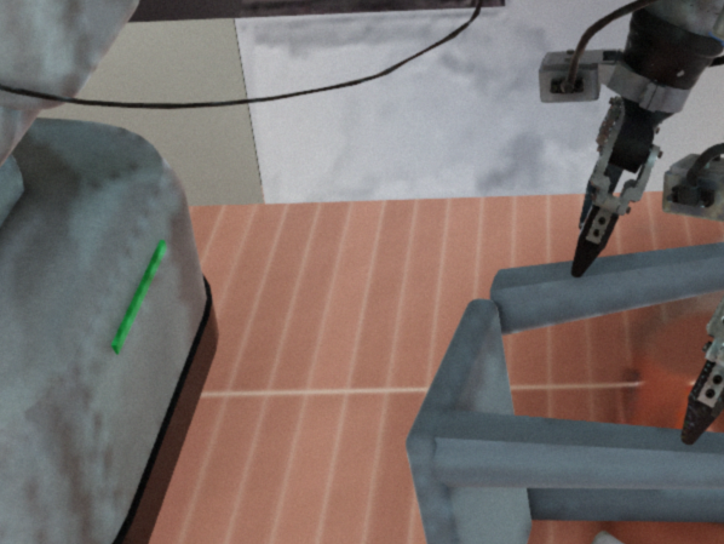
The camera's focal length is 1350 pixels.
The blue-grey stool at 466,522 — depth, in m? about 0.947 m
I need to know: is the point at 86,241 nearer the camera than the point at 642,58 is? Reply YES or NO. NO
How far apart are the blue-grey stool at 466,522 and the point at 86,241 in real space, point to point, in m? about 0.392 m
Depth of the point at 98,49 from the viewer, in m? about 0.950 m
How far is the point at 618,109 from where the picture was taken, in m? about 0.990 m
